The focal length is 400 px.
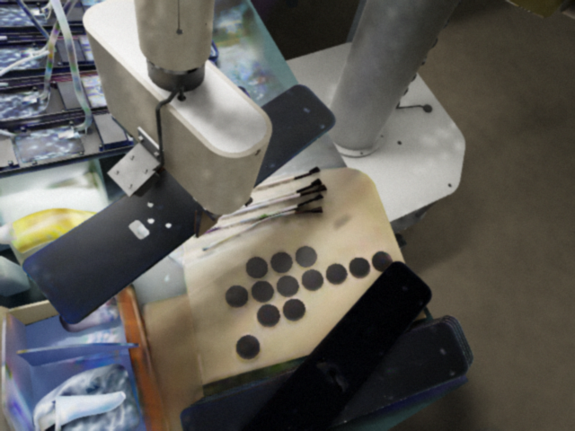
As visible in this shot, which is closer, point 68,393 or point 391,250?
point 68,393

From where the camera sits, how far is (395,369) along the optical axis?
518mm

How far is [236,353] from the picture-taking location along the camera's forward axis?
1.699 ft

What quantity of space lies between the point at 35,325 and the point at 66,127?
258 mm

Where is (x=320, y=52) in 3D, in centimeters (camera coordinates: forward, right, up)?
(123.2, 10.1, 50.2)

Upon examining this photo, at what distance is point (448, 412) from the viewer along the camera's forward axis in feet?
4.05

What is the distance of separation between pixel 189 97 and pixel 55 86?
0.42m

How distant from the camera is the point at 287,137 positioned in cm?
47.5

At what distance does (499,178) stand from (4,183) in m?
1.64

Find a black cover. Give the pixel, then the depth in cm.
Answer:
(59, 276), 35.1 cm

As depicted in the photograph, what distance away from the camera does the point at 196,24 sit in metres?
0.21

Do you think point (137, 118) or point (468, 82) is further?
point (468, 82)

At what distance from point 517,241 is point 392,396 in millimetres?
1244

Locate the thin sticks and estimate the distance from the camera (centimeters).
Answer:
(318,189), 61.5 centimeters

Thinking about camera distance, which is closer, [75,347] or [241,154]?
[241,154]

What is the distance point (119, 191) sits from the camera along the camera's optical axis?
1.922ft

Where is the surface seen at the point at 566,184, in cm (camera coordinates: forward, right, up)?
(163.9, 114.2, 12.7)

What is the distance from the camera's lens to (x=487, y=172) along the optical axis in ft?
5.28

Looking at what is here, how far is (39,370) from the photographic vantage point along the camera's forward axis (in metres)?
0.48
